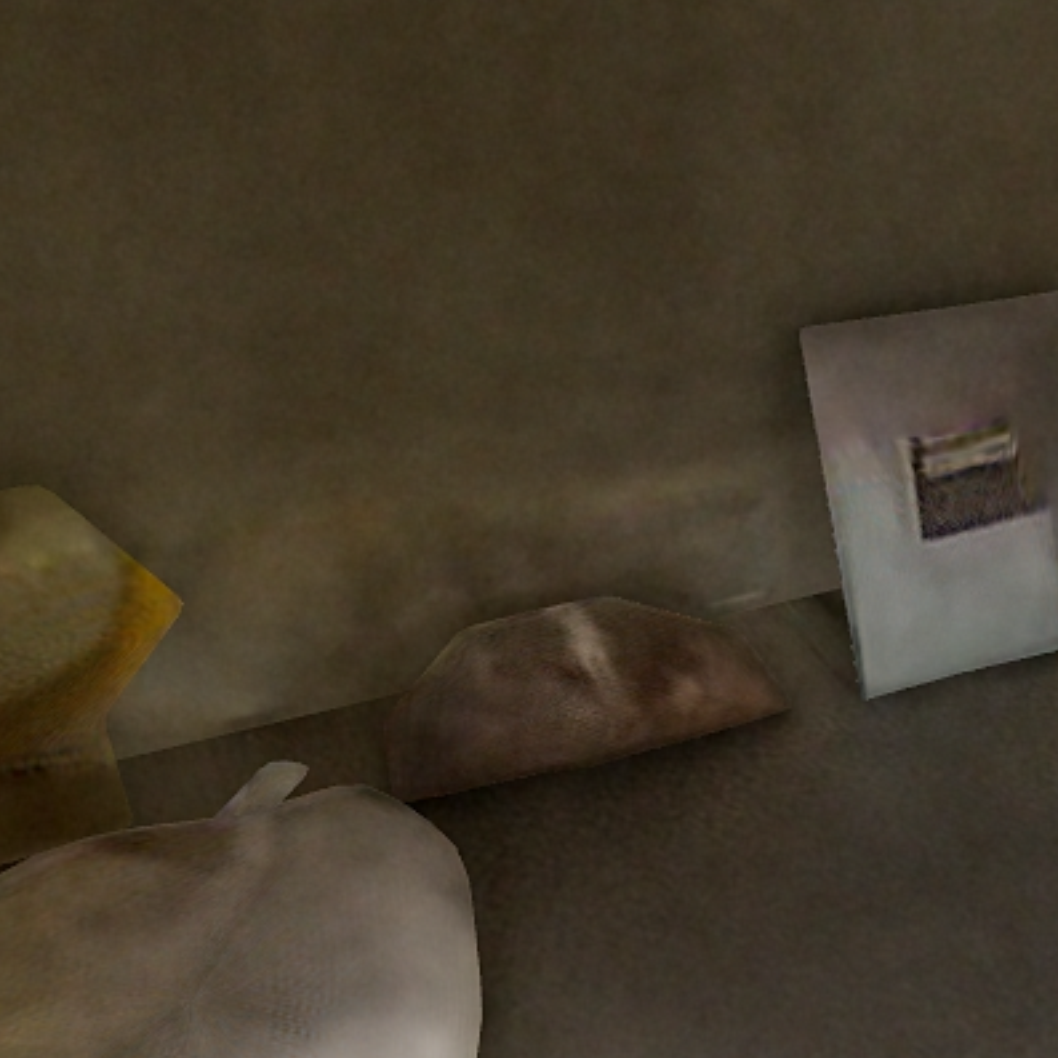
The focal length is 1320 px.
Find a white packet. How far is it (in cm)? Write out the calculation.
Position in the image: (968, 491)
Endpoints: (932, 309), (983, 665)
Size in pixels = √((983 - 932)² + (665 - 309)²) = 360 px
Real size ≈ 14.1 cm
Distance from the camera = focal length × real size / size in pixels = 1320 × 14.1 / 360 = 51.7 cm
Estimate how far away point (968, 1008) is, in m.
0.398
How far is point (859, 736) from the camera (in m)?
0.500
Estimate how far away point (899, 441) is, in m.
0.498
